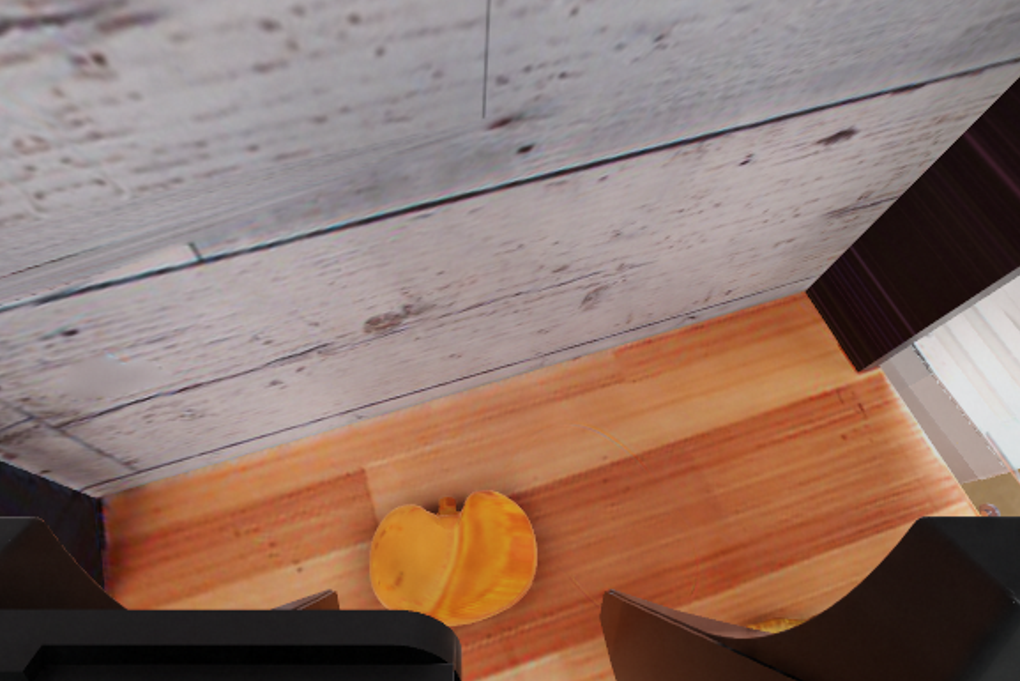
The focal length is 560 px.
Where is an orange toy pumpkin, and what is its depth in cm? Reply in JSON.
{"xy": [430, 565], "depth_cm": 19.4}
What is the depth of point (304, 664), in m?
0.04
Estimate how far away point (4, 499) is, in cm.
17.6
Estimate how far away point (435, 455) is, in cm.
23.7
